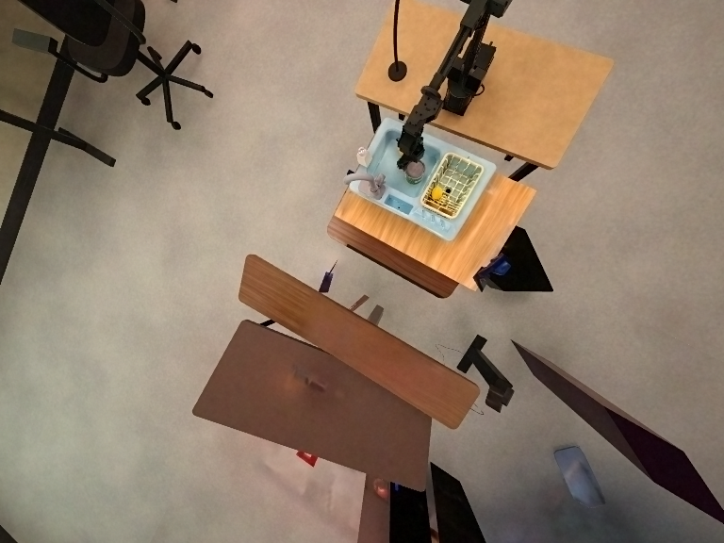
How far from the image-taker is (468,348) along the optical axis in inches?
57.36

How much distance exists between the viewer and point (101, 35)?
3.904 feet

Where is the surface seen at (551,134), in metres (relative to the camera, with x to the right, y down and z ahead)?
(0.658, -0.475, 0.780)

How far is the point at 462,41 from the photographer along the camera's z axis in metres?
0.466

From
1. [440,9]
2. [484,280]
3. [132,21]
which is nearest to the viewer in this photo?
[484,280]

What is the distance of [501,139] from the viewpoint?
0.808 m

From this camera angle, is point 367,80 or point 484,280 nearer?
point 484,280

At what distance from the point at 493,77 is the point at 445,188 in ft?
1.484

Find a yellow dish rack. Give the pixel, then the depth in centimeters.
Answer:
[447, 212], 75.6 centimeters

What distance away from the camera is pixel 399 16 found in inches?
33.76

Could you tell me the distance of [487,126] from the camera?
0.815 metres

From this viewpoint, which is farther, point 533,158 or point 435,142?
point 533,158

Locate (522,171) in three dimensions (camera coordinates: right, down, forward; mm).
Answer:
(674, -421, 944)

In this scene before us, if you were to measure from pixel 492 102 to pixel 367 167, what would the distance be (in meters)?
0.522

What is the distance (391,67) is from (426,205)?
0.589 meters

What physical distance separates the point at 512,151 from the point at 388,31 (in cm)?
66.0

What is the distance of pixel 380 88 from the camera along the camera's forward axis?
0.878m

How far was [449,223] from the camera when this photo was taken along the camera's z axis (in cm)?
70.9
